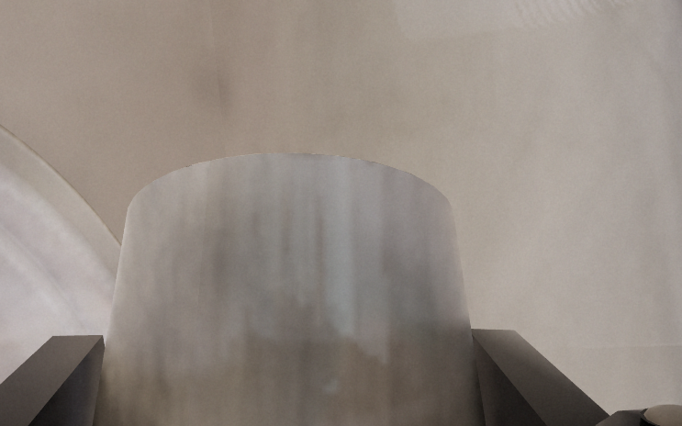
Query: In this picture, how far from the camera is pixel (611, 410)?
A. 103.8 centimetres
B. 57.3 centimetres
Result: B
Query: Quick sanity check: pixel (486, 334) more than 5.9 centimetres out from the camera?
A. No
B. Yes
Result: B
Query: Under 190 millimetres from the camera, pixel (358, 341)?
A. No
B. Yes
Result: B
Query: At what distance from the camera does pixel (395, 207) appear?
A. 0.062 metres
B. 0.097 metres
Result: B
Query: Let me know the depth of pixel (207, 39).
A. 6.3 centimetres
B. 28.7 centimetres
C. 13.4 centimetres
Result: B
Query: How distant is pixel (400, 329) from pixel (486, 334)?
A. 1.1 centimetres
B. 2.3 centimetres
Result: B
